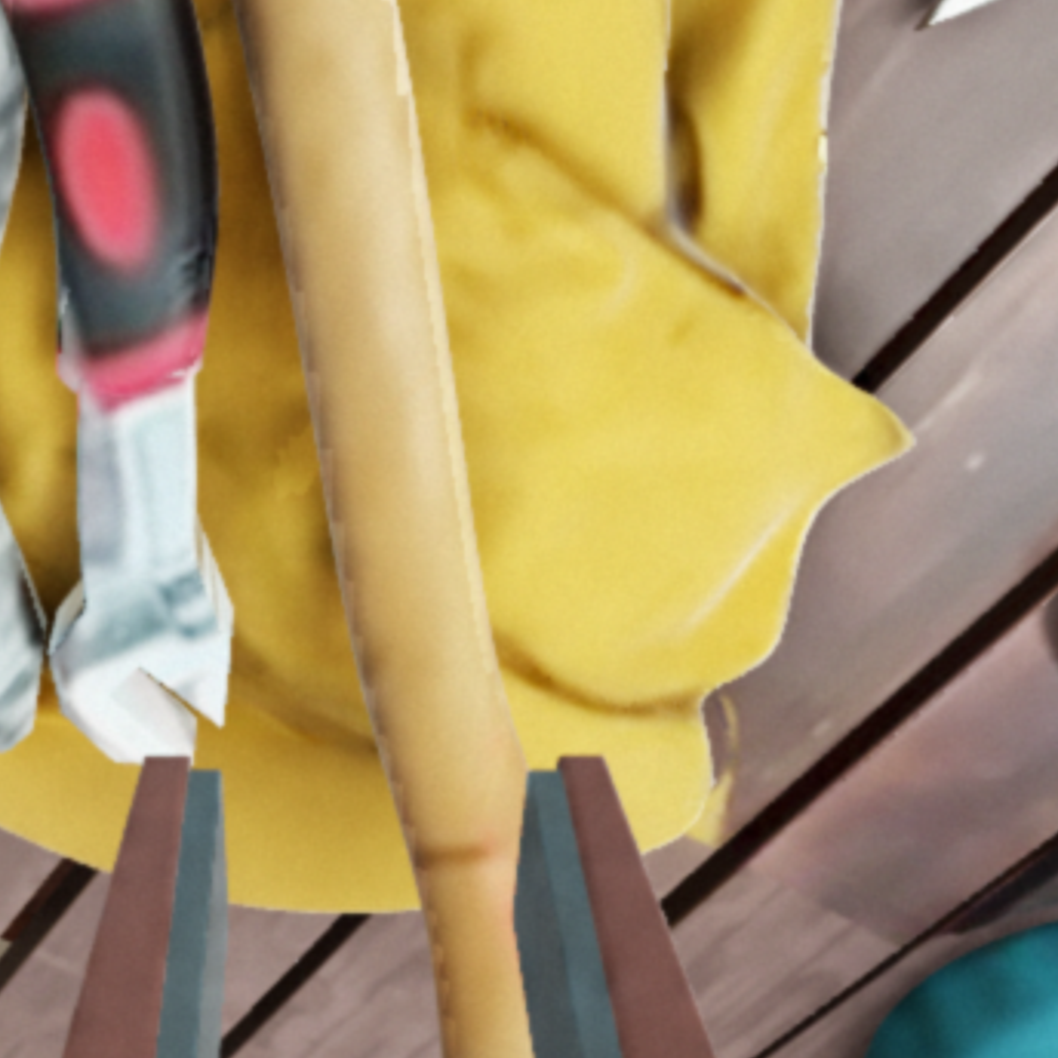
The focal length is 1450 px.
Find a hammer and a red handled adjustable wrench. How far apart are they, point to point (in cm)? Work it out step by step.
Hammer: pixel (342, 290), depth ≈ 20.3 cm
Red handled adjustable wrench: pixel (109, 118), depth ≈ 19.7 cm
Gap in the image plane ≈ 3.8 cm
Depth gap = 20.3 - 19.7 = 0.6 cm
Total distance = √(gap in the image plane² + depth gap²) = √(3.8² + 0.6²) = 3.8 cm
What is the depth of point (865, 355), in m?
0.305
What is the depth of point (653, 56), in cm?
22.3
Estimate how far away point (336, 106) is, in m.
0.192
